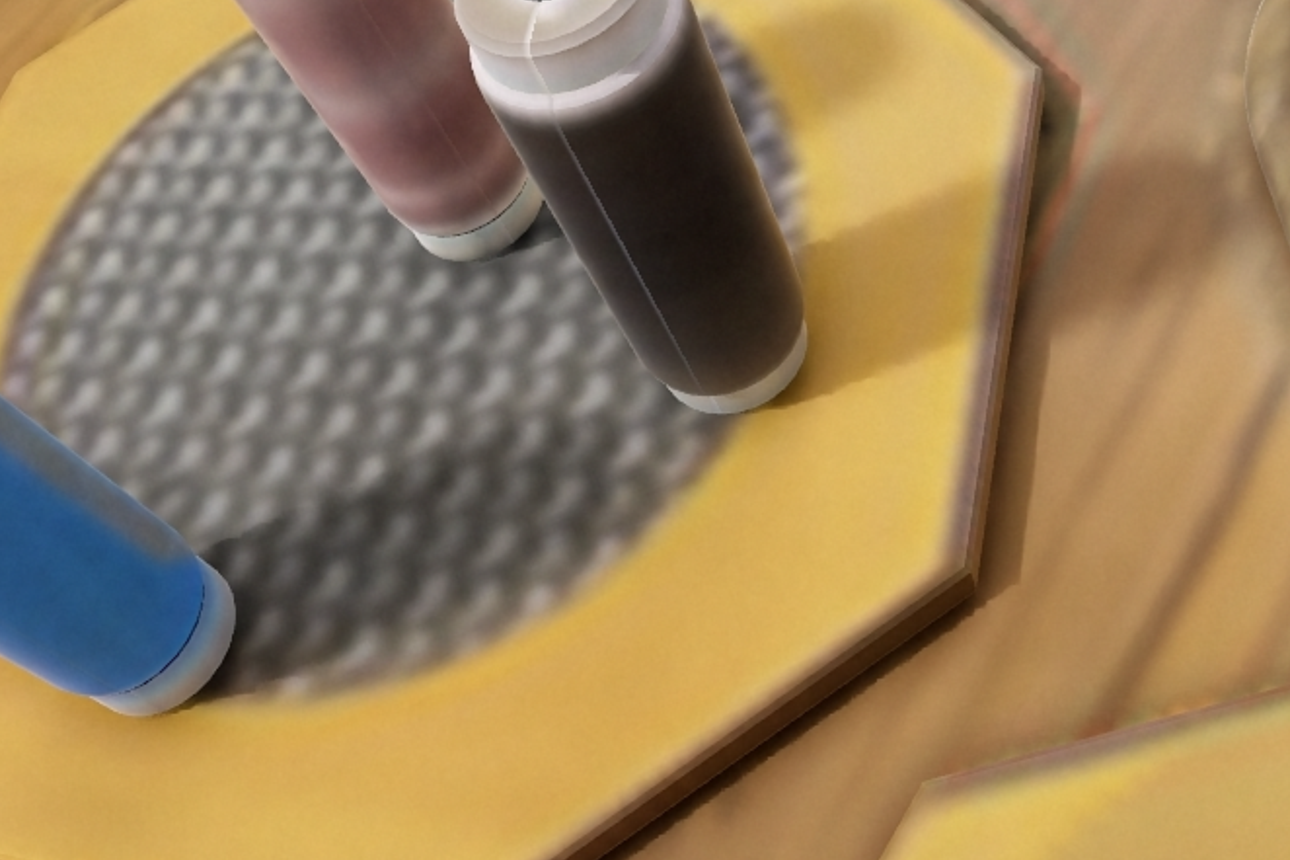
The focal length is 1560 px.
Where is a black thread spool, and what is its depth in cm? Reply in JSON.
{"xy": [607, 30], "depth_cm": 10.8}
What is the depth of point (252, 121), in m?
0.19
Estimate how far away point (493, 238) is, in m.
0.17
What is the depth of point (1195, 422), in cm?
14.3
